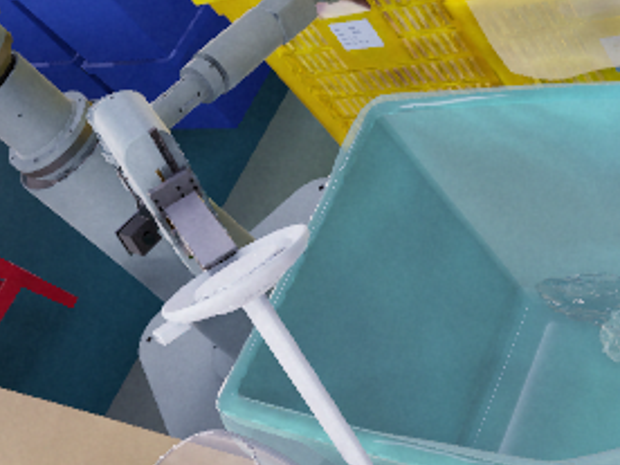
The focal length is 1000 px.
(1) Quick one: the surface at <84, 349> nearer the lens than the surface at <165, 248>? (yes/no)
Solution: no
(2) distance camera the surface at <16, 158>
Round it. Answer in a sentence.
Solution: I'd estimate 1.4 metres.
(3) In the actual world, the surface at <16, 158> is how far from the surface at <122, 409>? Round it. Tell me briefly.
Solution: Straight line: 1.1 metres.
(4) how far away is the surface at <120, 21> from the camera in this shot
Round it. Tell me briefly.
Solution: Maybe 2.6 metres.
(5) Determine whether the surface at <284, 216> is located at a distance greater than 3.7 metres from the camera. (yes/no)
Solution: no
(6) From this vantage point, how far off is the surface at <64, 122>? Round it. Answer in a sentence.
Solution: I'd estimate 1.4 metres.
(7) How far is the surface at <122, 409> from me, looking through this camera? Round it. Tell me briefly.
Solution: Roughly 2.4 metres.
(8) Could you work out the distance between the surface at <84, 349> and the surface at <165, 248>? Round it. Answer in a sentence.
Solution: They're about 1.2 metres apart.
